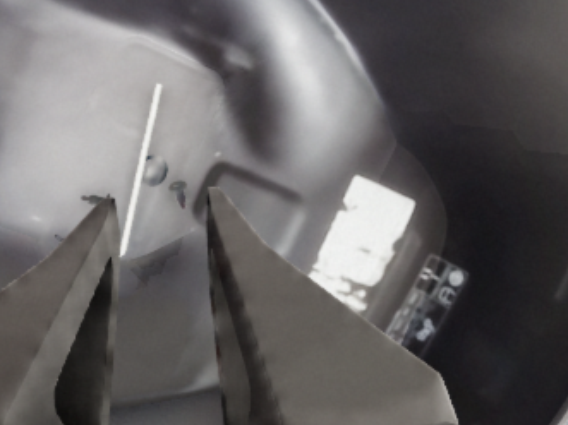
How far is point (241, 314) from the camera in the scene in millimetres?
66

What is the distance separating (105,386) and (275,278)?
5.2 cm

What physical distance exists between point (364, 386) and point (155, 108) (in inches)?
9.49

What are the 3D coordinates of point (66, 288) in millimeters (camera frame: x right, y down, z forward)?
(-33, 13, 67)

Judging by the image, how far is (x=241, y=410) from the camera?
0.092 meters

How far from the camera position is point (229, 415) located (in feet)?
0.300

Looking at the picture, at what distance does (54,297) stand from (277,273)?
0.111 feet

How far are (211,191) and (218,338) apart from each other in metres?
0.033

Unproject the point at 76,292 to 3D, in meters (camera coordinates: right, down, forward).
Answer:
(-0.033, 0.014, 0.071)

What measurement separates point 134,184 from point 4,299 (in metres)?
0.219

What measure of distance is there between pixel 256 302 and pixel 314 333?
0.010 meters

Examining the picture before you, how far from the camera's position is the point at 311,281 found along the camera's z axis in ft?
0.229

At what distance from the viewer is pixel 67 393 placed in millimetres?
89

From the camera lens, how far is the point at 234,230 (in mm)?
86

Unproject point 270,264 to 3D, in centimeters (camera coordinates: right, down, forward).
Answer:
(-0.2, 0.8, 7.5)

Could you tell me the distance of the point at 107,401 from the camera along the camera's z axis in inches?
3.75

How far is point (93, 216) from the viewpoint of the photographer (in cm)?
9.5

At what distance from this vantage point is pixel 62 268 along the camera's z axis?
0.073 m
